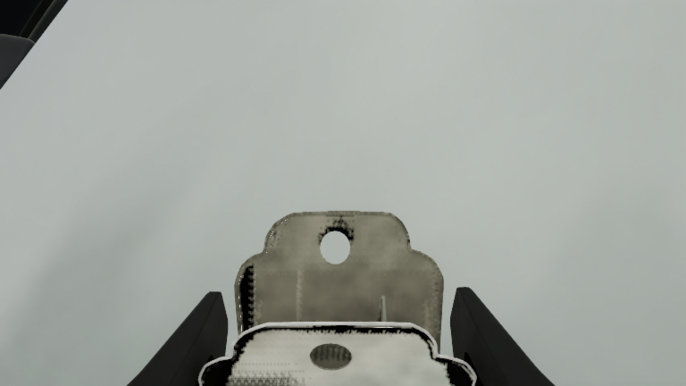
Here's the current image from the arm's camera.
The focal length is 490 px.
Estimate the camera's range to pixel [313, 356]. Reply in plain English.
Answer:
The distance from the camera to pixel [313, 356] is 5.5in.
how far away is pixel [373, 297] from the camera in this shot
Reply in plain English.
Answer:
The distance between the lens and pixel [373, 297] is 5.4in.
Is pixel [289, 367] further away from the camera than pixel [303, 282]?
Answer:
No.
